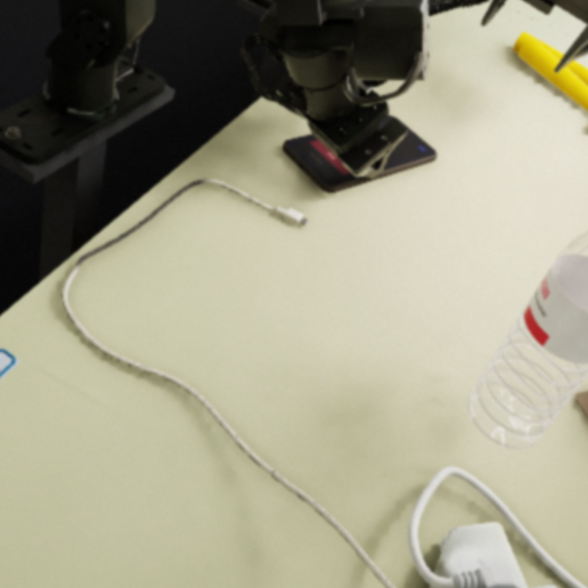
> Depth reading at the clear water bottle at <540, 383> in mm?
The depth is 577 millimeters.
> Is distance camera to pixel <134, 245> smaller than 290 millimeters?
no
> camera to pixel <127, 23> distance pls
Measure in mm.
Roughly 674 millimeters from the viewpoint.
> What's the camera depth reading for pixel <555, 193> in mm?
Close to 907 millimeters.
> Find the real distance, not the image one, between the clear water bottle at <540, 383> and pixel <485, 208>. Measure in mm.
The distance is about 320 millimeters.
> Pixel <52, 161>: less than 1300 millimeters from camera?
yes
